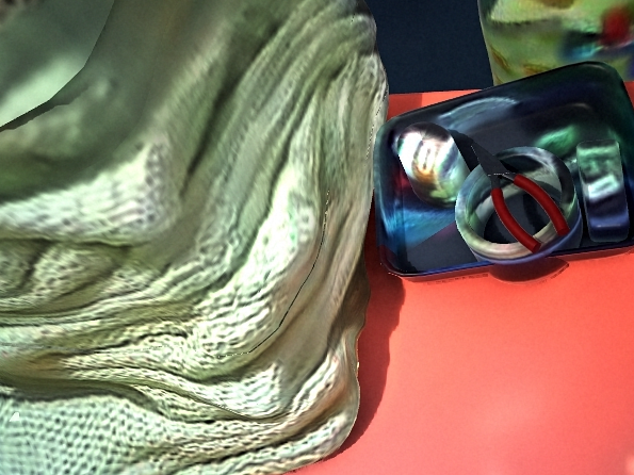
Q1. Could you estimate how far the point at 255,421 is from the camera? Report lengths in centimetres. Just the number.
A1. 42.3

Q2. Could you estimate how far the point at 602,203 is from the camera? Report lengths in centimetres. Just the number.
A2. 42.8

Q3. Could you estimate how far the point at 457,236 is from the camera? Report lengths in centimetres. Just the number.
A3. 48.9

